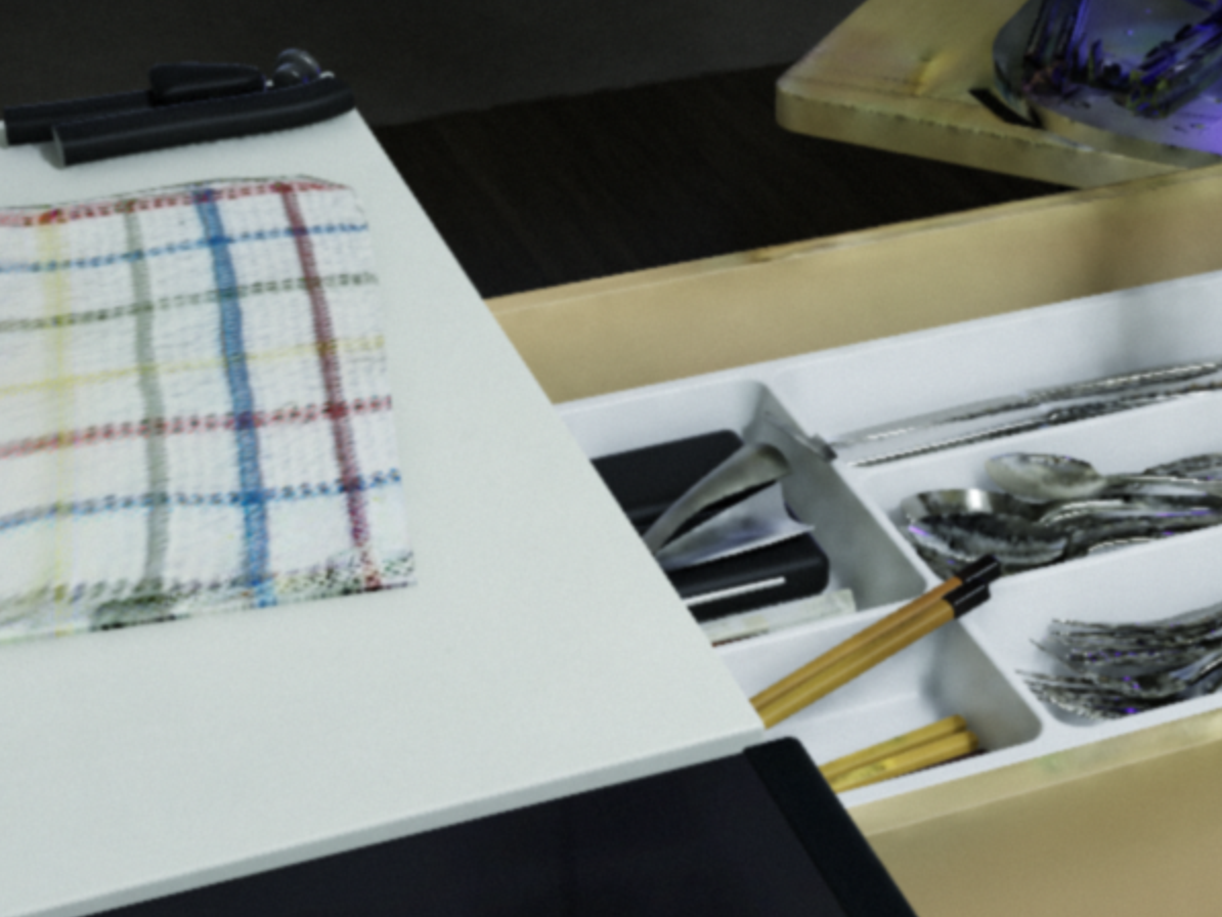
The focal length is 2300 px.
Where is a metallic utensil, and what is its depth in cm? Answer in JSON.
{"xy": [915, 420], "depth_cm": 104.4}
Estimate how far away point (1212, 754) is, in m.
0.748
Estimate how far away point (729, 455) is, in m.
0.983
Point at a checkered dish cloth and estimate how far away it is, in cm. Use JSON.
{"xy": [191, 375], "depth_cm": 76.2}
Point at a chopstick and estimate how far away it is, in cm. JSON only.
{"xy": [950, 602], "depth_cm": 85.3}
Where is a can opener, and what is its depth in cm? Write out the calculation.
Location: (99, 132)
Endpoints: (6, 133), (337, 78)
Size in the image = sqrt((337 - 6)^2 + (133 - 78)^2) = 336 px
Real size: about 13.2 cm
Depth = focal length * real size / size in the image = 2300 * 13.2 / 336 = 90.4 cm
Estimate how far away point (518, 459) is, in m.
0.723
